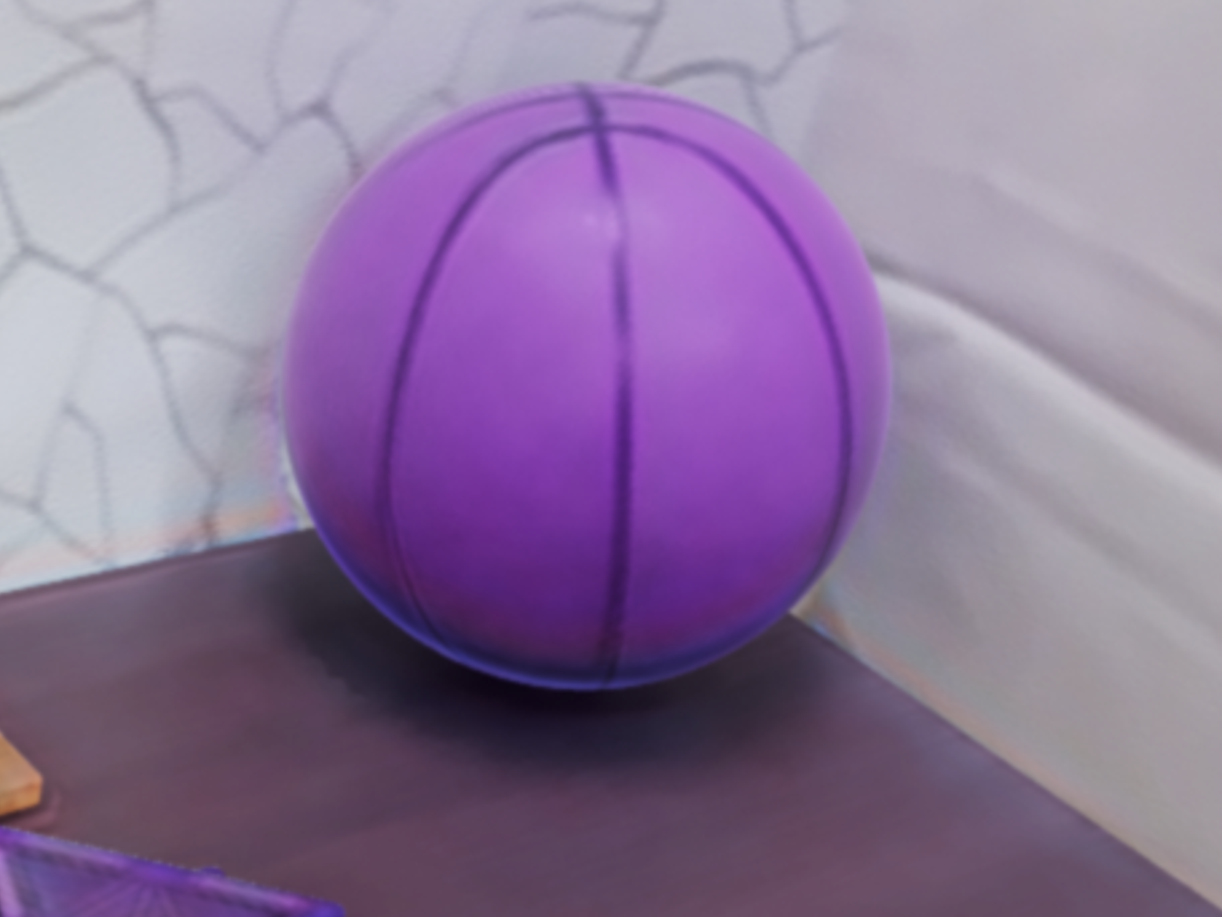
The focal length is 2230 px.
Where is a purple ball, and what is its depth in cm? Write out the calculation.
Location: (649, 427)
Edge pixels: (279, 384), (891, 384)
Apparent span = 891 - 279 = 612 px
True span: about 12.9 cm
Distance from the camera = focal length * true span / apparent span = 2230 * 12.9 / 612 = 47.0 cm
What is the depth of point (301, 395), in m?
0.476
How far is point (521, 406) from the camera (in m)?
0.439
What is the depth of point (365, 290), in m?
0.458
